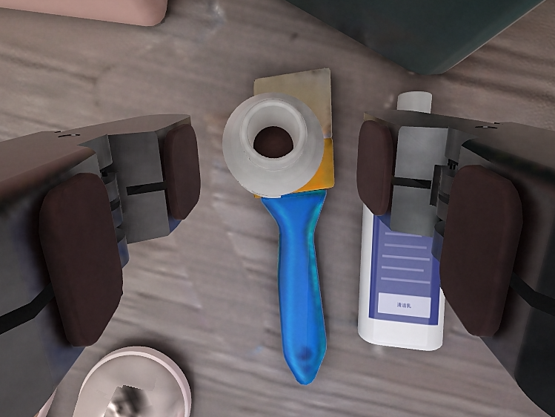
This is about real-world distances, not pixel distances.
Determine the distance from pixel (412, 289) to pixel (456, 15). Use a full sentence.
Pixel (412, 289) and pixel (456, 15) sit about 13.3 cm from each other.
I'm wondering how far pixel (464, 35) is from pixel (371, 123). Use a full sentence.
A string stretched from pixel (371, 123) to pixel (464, 35) would measure 8.2 cm.
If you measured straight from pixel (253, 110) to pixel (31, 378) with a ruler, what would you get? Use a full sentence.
Pixel (31, 378) lies at a distance from pixel (253, 110) of about 8.6 cm.
